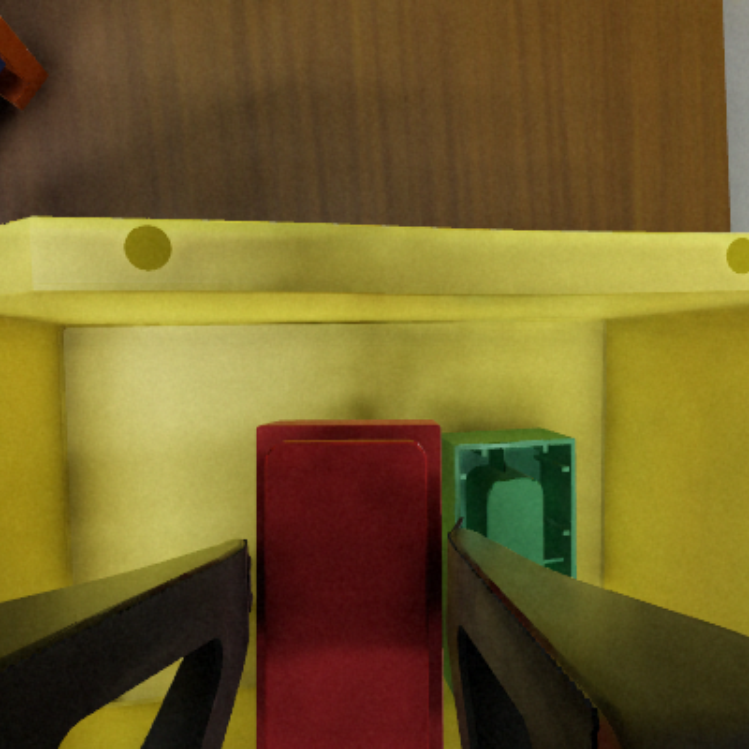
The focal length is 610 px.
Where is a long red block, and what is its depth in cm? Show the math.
Pixel: (379, 489)
Edges: (256, 584), (441, 584)
Size in the image = 441 − 256 = 185 px
Physical size ≈ 3.1 cm
Depth = focal length × physical size ÷ size in the image = 610 × 3.1 ÷ 185 = 10.2 cm
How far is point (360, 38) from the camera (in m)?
0.159
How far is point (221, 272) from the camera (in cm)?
7.8
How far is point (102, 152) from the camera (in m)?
0.147
